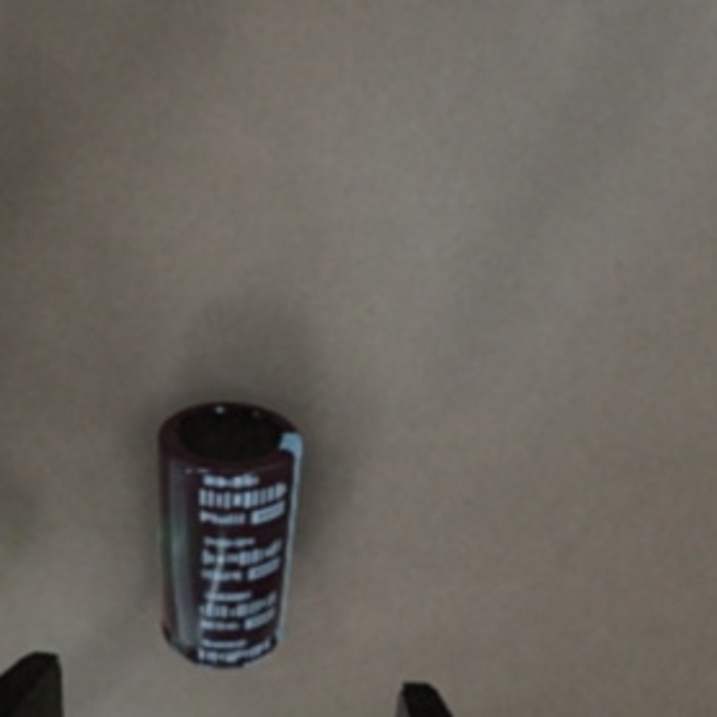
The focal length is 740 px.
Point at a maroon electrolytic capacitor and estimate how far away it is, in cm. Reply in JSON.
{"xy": [233, 568], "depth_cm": 16.1}
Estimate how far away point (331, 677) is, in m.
0.223
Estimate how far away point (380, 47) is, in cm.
14.1
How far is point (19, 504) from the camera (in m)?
0.195
